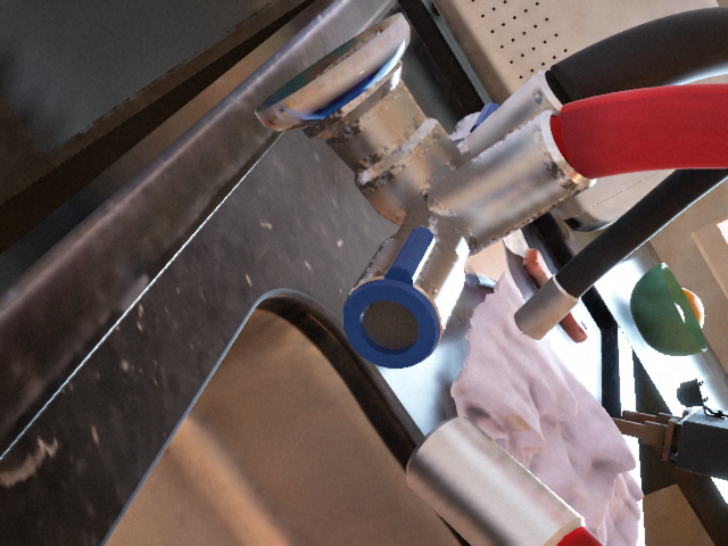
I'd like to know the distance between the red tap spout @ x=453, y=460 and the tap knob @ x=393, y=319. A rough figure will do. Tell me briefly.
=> Straight line: 4 centimetres.
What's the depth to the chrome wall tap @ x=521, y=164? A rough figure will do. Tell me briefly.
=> Estimated at 26 centimetres.
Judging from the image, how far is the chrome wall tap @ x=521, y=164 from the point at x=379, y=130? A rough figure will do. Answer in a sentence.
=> It comes to 4 centimetres.
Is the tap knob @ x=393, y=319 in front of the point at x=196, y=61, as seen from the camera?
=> Yes
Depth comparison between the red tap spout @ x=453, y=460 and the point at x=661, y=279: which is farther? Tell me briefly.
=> Probably the point at x=661, y=279.
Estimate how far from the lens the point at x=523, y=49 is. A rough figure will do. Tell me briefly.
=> 114 centimetres or so.
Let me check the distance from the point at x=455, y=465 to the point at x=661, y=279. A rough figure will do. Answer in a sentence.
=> My estimate is 114 centimetres.
